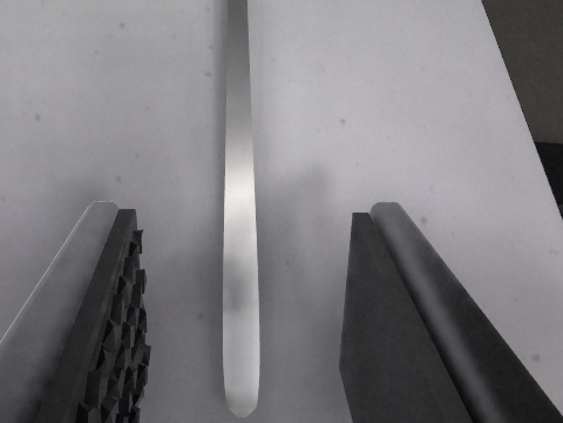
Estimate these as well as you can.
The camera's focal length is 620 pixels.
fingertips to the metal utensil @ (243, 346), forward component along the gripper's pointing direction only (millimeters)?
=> About 16 mm along the axis.
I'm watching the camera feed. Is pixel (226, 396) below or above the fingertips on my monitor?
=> Pixel (226, 396) appears below the fingertips in the photo.
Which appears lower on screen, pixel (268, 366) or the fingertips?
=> In the 2D image, pixel (268, 366) appears lower than the fingertips.
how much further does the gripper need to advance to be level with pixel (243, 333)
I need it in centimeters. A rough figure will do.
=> 2 cm from the fingertips.
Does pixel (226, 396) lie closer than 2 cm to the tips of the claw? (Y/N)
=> N
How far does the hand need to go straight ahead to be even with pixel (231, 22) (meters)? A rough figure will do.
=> Pixel (231, 22): 0.04 m.
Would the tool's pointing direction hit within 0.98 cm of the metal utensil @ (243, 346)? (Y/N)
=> N
